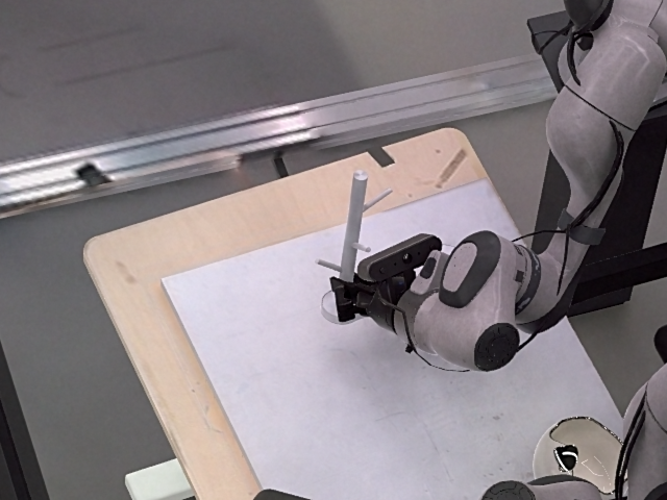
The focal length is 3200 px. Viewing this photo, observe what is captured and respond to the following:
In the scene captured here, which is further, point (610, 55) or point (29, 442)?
point (610, 55)

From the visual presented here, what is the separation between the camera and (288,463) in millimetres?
4416

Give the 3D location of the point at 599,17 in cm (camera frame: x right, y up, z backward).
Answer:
(34.7, 30.4, -417.4)

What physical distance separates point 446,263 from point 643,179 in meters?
0.88

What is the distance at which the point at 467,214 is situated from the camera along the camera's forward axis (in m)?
4.67

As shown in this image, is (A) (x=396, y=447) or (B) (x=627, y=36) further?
(A) (x=396, y=447)

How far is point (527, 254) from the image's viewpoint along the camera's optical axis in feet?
13.83

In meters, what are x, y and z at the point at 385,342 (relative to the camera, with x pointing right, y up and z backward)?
(0.073, -0.131, -4.535)

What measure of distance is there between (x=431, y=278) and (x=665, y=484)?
1.804ft

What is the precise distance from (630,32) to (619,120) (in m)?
0.12

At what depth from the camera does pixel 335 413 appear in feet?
14.65

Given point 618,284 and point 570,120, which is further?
point 618,284

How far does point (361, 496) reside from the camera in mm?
4393

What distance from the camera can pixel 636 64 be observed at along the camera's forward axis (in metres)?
4.12

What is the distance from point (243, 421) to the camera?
4.45 meters

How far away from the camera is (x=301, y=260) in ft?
15.11

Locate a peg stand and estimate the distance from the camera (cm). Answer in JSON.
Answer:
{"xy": [359, 190], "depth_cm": 429.6}

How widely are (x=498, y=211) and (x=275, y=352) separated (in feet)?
1.35
